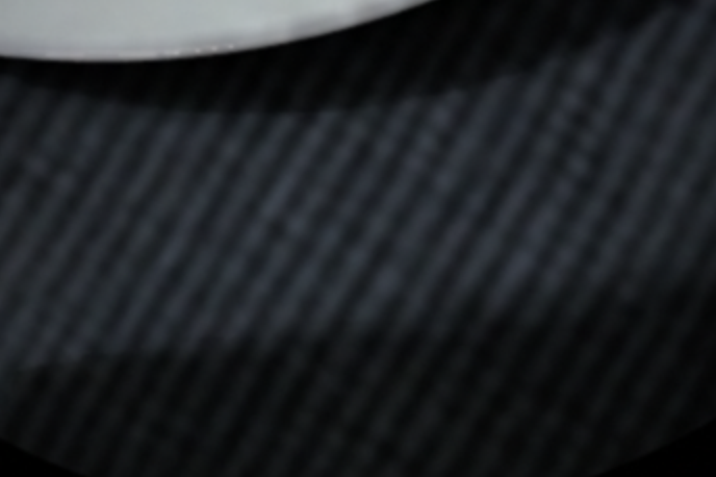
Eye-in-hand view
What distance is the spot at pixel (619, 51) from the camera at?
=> 109 millimetres
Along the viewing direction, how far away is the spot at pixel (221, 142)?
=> 110 millimetres
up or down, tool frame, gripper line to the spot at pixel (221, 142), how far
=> 20 millimetres up
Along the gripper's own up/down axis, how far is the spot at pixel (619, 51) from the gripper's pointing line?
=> 27 millimetres up
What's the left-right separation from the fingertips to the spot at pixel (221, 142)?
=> 10 millimetres left
